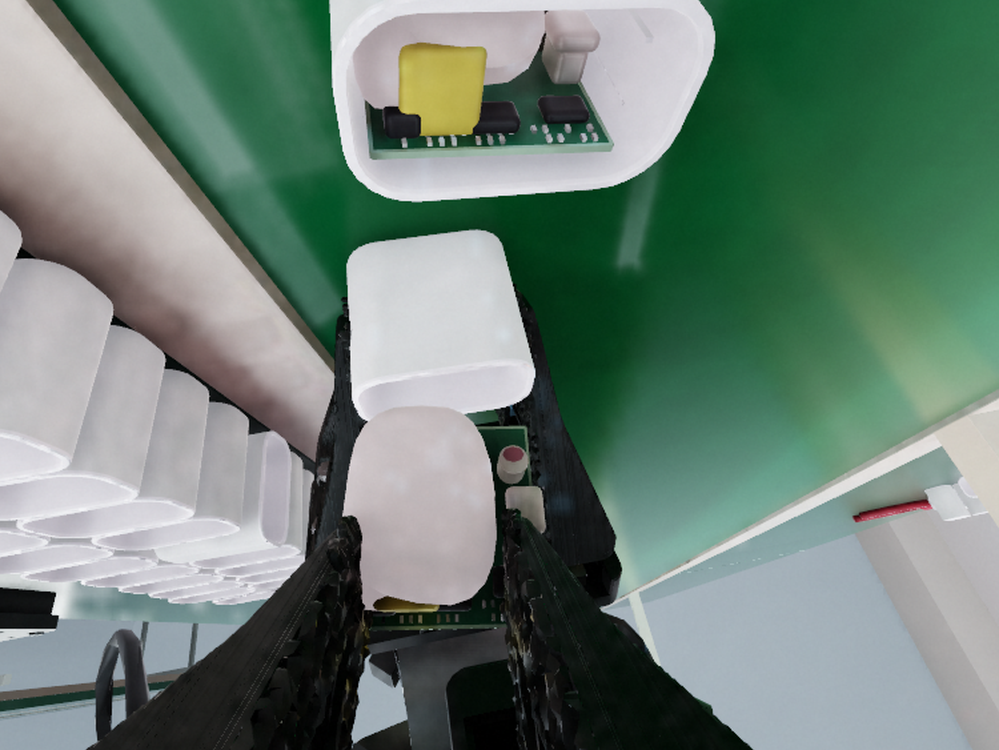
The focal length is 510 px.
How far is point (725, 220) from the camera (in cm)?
15.4
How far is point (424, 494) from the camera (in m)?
0.087
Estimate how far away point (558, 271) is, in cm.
16.3
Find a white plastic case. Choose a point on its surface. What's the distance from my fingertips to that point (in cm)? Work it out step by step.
Where the fingertips would meet: at (437, 542), depth ~ 9.4 cm
White plastic case: at (460, 337), depth ~ 12.0 cm
Ahead = object depth - fingertip depth = 12.0 - 9.4 = 2.6 cm
Right of the fingertips ~ 0.4 cm
Down from the fingertips ~ -3.7 cm
Total distance = sqrt(ahead**2 + right**2 + down**2) = sqrt(2.6**2 + 0.4**2 + (-3.7)**2) = 4.5 cm
